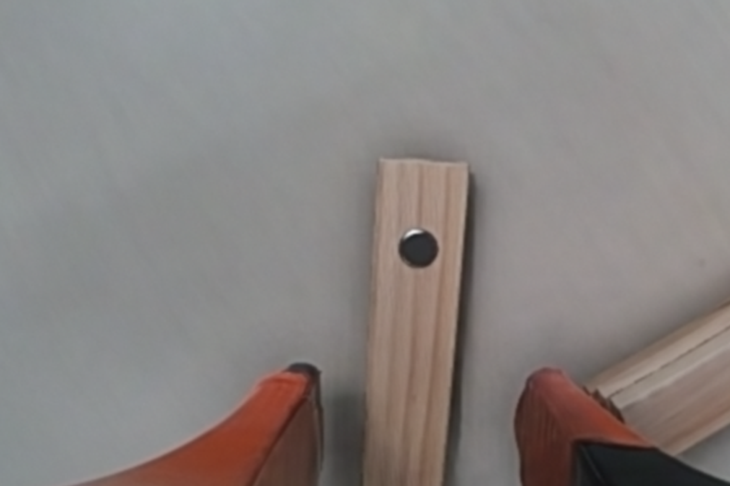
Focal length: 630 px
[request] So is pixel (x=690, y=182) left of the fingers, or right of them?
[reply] Right.
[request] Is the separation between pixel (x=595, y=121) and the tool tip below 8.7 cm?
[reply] Yep.
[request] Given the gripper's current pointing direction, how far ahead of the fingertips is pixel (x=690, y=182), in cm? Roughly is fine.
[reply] 2 cm.
